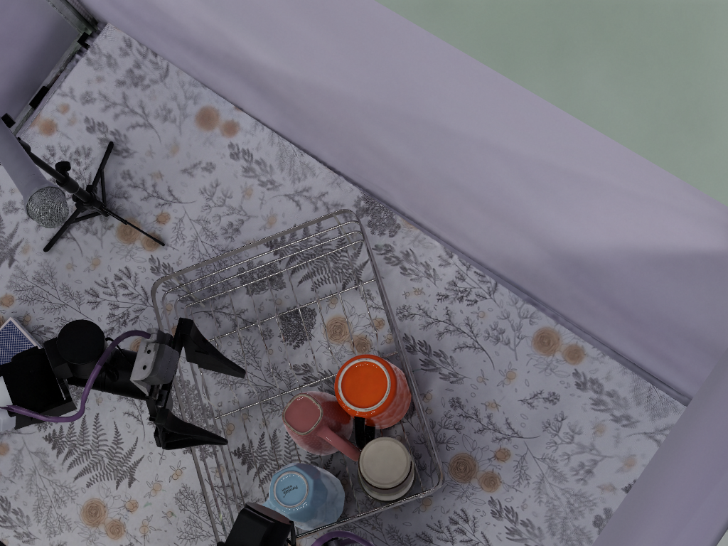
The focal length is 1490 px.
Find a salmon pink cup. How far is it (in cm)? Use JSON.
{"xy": [320, 429], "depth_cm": 191.5}
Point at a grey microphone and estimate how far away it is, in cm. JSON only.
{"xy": [34, 186], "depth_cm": 176.1}
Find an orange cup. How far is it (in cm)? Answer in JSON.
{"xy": [369, 386], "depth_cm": 192.6}
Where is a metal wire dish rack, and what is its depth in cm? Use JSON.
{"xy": [369, 512], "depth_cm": 188.1}
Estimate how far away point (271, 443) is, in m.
2.025
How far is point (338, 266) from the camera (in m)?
2.101
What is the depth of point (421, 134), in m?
1.498
